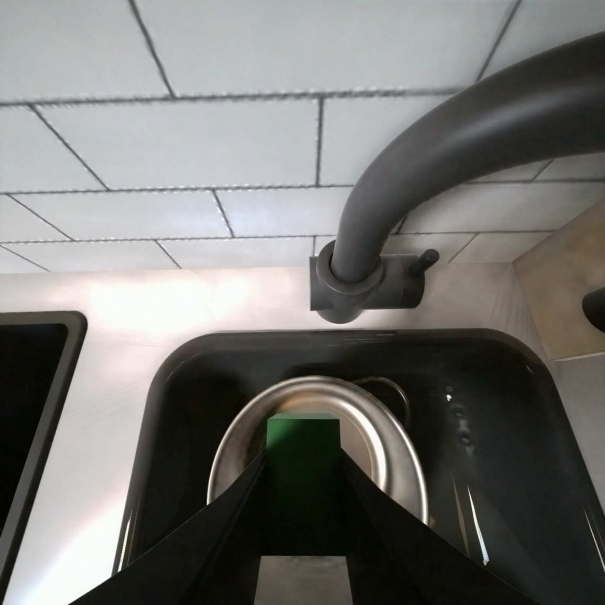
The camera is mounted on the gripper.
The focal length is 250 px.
Tell me the distance from the viewpoint to the tap spout at (522,98). Measure in m. Answer in a sentence.
The camera is 0.047 metres from the tap spout at (522,98).
Who's closer to the camera, pixel (167,478) or pixel (261,98)? Answer in a sentence.
Pixel (261,98) is nearer the lens.
the camera and the green block at (296,499) less than 0.2 metres apart? (yes/no)
Yes
For this image, determine the depth of pixel (98,427). Measure in m. Answer in a sentence.
I'd estimate 0.147 metres.
please estimate depth for the tap lever at (417,274)
Measure in m. Answer in a sentence.
Its depth is about 0.129 metres.
The green block at (296,499) and the tap lever at (417,274): distance (m)? Answer in a sentence.
I get 0.112 metres.
